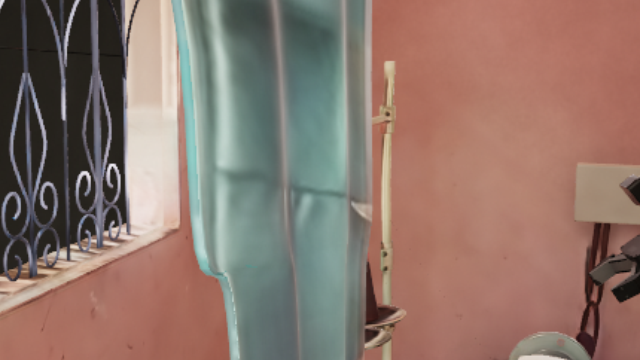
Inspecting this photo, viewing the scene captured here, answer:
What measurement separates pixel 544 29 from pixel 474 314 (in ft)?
1.987

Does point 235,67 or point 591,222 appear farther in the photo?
point 591,222

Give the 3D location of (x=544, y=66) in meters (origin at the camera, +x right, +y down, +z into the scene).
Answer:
(0.446, -0.227, 2.247)

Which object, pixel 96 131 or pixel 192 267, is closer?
pixel 96 131

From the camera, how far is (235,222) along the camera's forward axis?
72.3cm

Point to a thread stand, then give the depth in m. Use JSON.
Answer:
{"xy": [372, 338], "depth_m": 1.699}

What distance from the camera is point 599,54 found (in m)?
2.214

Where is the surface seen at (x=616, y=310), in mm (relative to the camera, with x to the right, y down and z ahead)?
(601, 264, 2274)

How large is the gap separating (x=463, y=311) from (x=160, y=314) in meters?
0.939

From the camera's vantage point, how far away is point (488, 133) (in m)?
2.296

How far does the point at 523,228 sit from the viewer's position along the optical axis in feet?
7.558

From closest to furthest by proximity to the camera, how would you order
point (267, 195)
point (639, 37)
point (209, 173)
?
point (209, 173) → point (267, 195) → point (639, 37)

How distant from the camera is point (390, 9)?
2317mm

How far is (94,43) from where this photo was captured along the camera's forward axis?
4.736 ft

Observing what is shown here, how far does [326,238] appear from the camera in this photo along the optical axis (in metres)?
0.867

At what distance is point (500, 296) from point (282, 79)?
5.370ft

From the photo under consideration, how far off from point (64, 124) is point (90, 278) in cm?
19.0

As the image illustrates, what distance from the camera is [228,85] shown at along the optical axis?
2.295 feet
